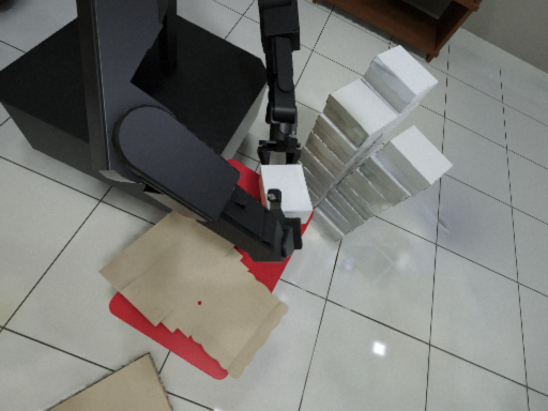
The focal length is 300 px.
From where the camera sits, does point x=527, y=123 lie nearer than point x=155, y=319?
no
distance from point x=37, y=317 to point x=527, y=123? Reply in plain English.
From point x=37, y=317 to point x=527, y=123 it is 255.0 cm.
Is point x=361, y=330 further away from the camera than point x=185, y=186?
yes
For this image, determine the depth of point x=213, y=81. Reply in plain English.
The range from the camera to point x=213, y=81 is 98.6 cm.
